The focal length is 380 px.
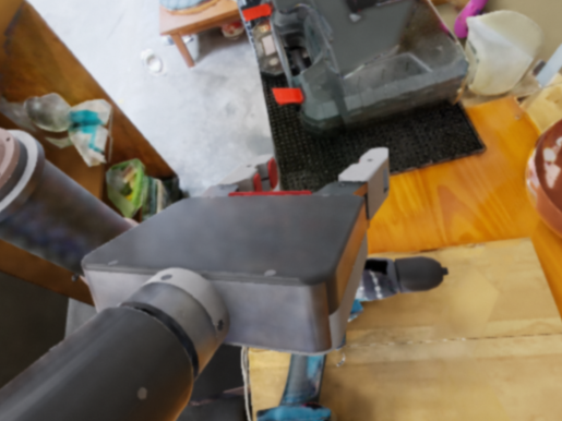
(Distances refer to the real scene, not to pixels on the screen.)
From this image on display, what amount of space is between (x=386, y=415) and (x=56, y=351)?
0.39 m

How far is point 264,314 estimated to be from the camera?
0.17 metres

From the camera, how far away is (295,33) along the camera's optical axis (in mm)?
642

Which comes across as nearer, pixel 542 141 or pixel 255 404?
pixel 255 404

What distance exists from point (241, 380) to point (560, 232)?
1.00m

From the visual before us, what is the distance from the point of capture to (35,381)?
11.3cm

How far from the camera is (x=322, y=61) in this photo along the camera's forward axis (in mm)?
563

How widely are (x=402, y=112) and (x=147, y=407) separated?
54.1cm

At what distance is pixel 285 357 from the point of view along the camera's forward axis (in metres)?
0.47

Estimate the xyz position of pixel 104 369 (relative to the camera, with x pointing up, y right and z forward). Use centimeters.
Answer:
(-5.0, -5.6, 12.0)

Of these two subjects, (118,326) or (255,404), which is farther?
(255,404)

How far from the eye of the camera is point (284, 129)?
64.8cm

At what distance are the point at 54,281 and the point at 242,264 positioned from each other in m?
1.48

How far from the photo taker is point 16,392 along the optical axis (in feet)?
0.36

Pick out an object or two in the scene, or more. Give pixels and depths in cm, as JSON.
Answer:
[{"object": "cream-white container", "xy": [498, 53], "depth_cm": 56.3}, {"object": "dark grey tool case", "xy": [363, 80], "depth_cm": 54.3}]

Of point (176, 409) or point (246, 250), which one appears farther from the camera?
point (246, 250)

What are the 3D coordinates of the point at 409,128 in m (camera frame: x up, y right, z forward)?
(0.131, 0.205, 0.601)

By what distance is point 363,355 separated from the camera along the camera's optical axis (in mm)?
449
